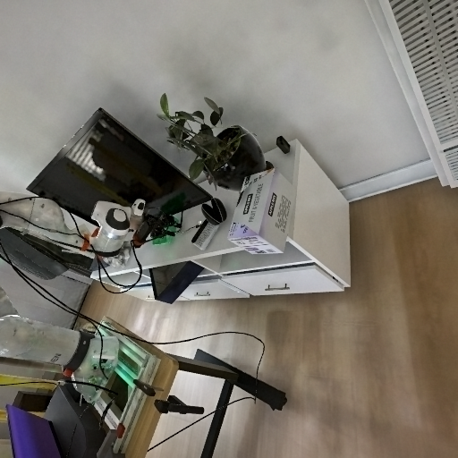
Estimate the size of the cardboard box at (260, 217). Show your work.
True span ~ 29.9 cm
Edge pixels: (253, 253), (271, 169)
Span in pixels = sqrt((271 - 253)**2 + (253 - 169)**2) = 86 px
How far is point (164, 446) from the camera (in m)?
1.68
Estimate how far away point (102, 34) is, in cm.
99.6
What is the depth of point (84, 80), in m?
1.17
